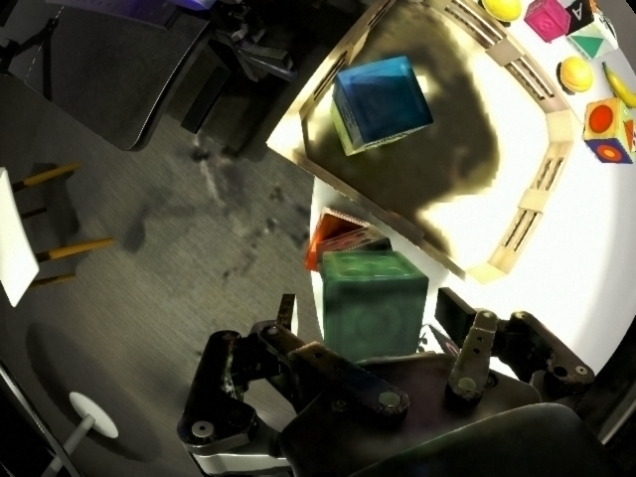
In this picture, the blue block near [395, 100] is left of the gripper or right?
Right
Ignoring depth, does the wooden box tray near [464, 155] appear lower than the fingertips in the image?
No
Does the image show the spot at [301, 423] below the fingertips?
Yes
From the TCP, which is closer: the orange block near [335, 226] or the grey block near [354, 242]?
The grey block
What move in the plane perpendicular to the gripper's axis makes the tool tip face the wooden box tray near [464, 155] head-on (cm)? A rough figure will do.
Right: 14 cm, up: 10 cm
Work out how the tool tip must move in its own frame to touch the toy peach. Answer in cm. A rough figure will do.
Right: 33 cm, up: 25 cm, forward: 9 cm
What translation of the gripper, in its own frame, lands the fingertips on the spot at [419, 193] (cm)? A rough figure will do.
Right: 8 cm, up: 6 cm, forward: 13 cm
